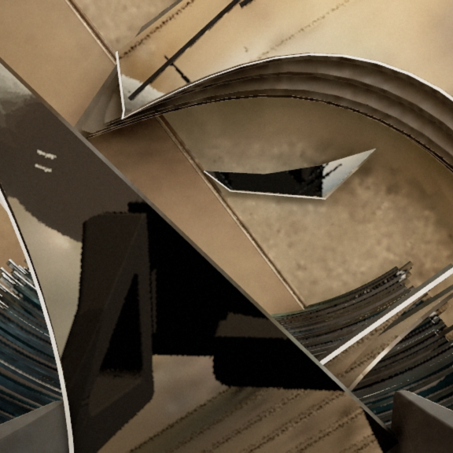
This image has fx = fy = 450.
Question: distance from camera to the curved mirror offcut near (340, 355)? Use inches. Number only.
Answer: 4.8

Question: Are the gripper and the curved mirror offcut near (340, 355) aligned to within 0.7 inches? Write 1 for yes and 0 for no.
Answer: 0

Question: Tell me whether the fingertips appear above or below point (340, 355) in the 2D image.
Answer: below

